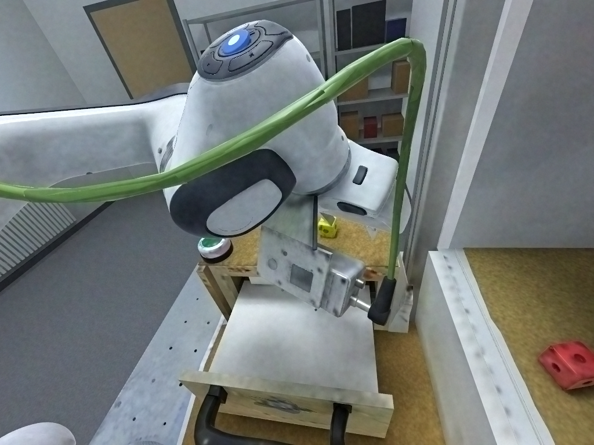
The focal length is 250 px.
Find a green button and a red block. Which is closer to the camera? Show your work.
Green button: at (212, 254), depth ≈ 50.6 cm
Red block: at (558, 362), depth ≈ 26.7 cm
Comparison: 26.7 < 50.6
Closer: red block
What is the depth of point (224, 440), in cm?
33.8
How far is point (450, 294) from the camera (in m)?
0.377
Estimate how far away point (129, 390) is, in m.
0.759
